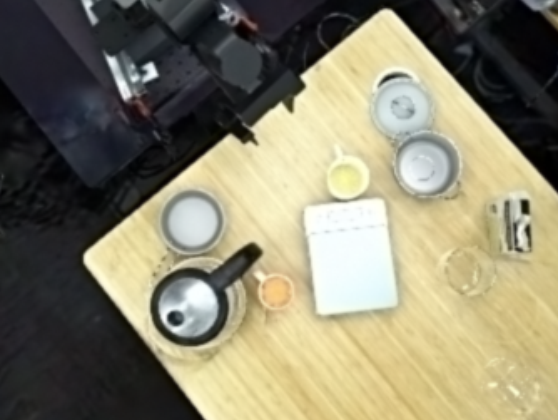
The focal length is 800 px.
Between the spot at pixel 92,323 and the kitchen scale located at 341,238, the greater distance from the camera belongs to the spot at pixel 92,323.
As for the spot at pixel 523,114 and the spot at pixel 223,375, the farther away is the spot at pixel 523,114.
Measured in 3D, the distance from the grey lid located at 386,107 to the kitchen scale located at 341,238 is twenty-six centimetres.
